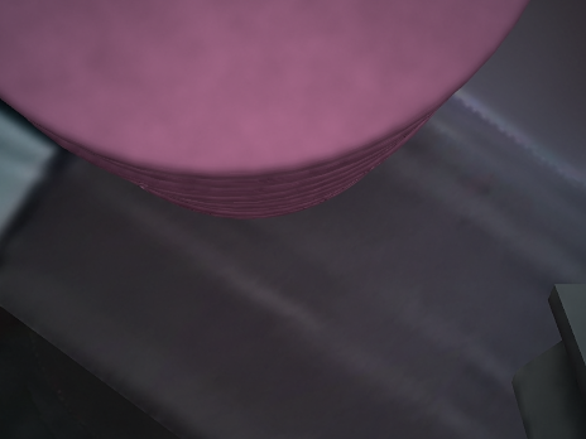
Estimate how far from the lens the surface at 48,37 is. Approx. 81 millimetres
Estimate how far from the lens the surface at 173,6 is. Approx. 81 millimetres
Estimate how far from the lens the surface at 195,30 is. Approx. 81 millimetres
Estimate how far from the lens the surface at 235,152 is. Approx. 80 millimetres
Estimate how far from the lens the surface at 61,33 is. Approx. 81 millimetres
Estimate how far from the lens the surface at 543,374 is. Approx. 86 millimetres
